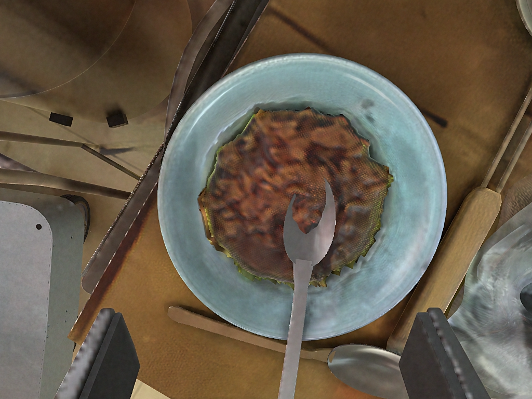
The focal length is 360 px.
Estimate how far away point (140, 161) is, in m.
1.10
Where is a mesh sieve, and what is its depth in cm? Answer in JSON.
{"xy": [439, 271], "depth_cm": 26.8}
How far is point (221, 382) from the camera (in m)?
0.29
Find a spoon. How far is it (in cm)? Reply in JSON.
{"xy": [306, 257], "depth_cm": 24.4}
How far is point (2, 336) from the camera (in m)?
0.80
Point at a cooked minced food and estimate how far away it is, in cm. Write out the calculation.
Pixel: (254, 209)
Opposite edges: (233, 259), (361, 135)
Size in the image = sqrt((361 - 233)**2 + (259 - 135)**2) = 178 px
Actual size ~ 12.4 cm
Distance = focal length * actual size / size in the image = 360 * 12.4 / 178 = 25.1 cm
